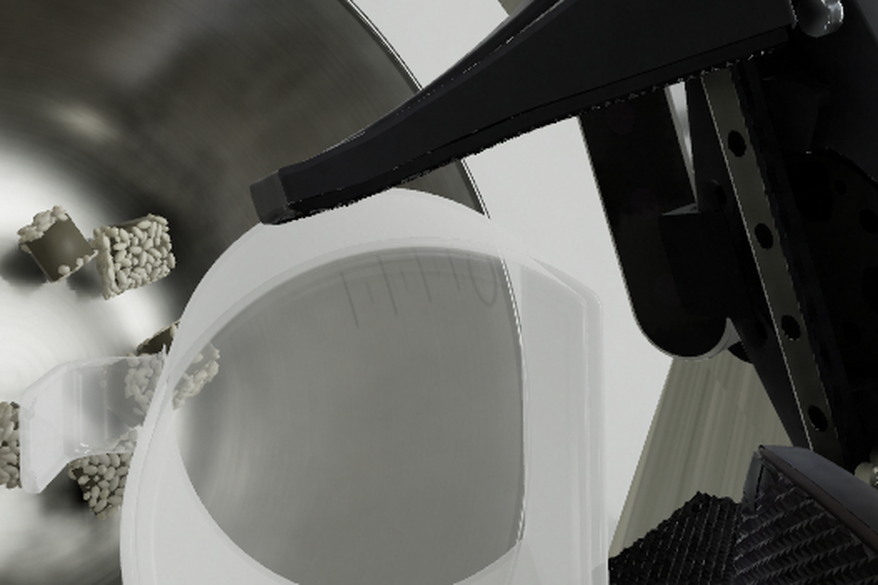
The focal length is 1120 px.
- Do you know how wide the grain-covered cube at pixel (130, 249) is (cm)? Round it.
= 2
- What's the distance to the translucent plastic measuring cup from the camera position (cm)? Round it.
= 11
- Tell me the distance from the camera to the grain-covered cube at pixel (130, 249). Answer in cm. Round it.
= 32
